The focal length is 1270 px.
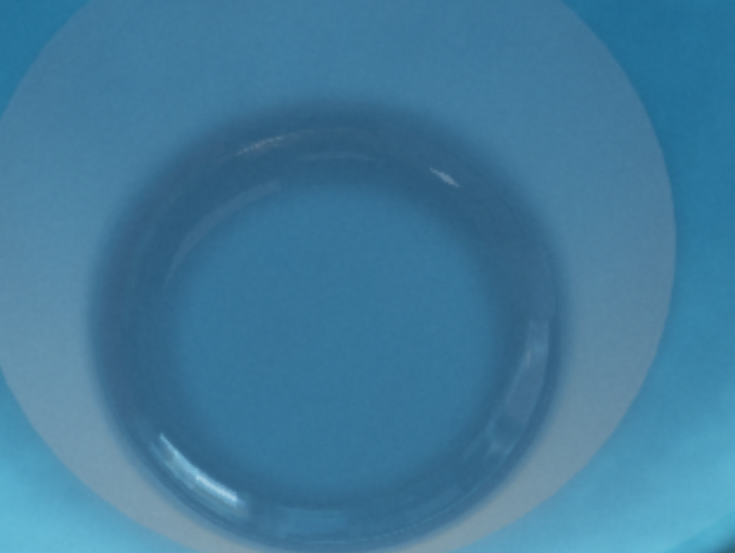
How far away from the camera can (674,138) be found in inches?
4.26

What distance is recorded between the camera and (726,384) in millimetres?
83

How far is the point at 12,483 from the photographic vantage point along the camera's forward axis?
82mm

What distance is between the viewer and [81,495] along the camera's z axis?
0.096 m

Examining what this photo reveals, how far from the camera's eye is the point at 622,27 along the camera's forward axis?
0.110 metres

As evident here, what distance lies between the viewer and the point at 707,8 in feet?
0.323

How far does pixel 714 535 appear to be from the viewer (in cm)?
5.7
